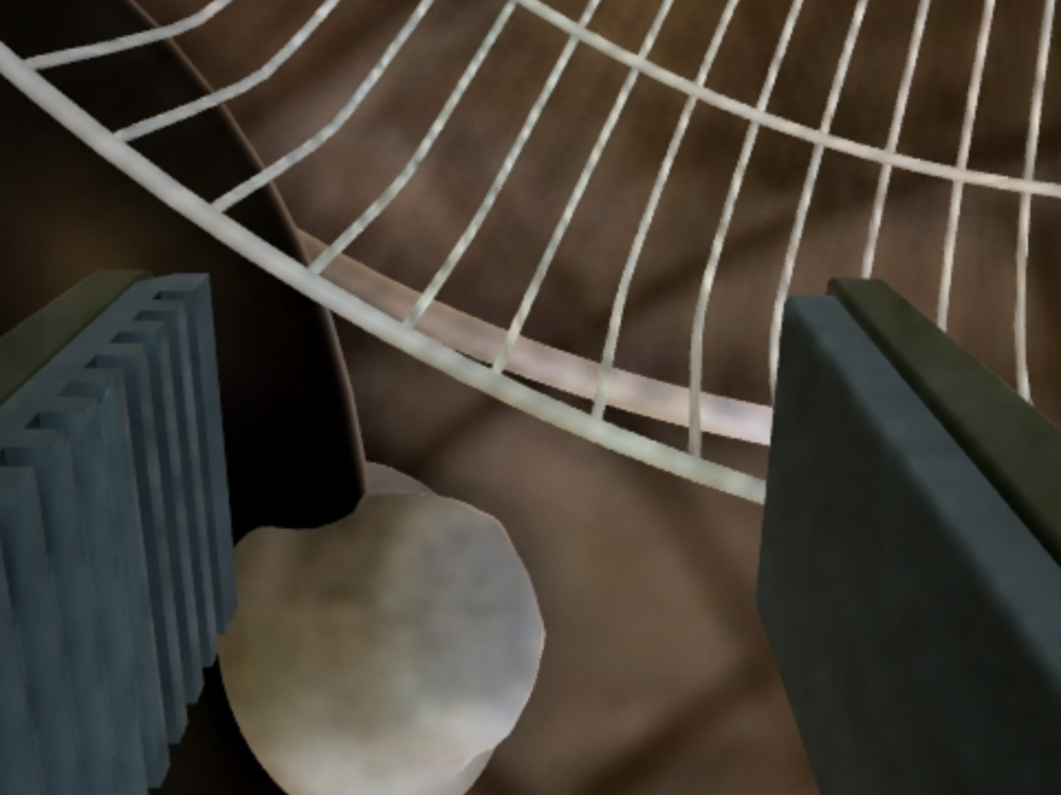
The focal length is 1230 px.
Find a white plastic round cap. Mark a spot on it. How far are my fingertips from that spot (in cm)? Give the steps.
Where the fingertips would meet: at (489, 452), depth ≈ 8.3 cm
White plastic round cap: at (397, 692), depth ≈ 14.7 cm
Forward = object depth - fingertip depth = 14.7 - 8.3 = 6.4 cm
Right of the fingertips ≈ -1.3 cm
Down from the fingertips ≈ 3.0 cm
Distance = √(forward² + right² + down²) = √(6.4² + (-1.3)² + 3.0²) = 7.2 cm
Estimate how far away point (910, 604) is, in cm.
5.2
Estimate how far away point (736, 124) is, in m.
0.178
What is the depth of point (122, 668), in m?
0.062
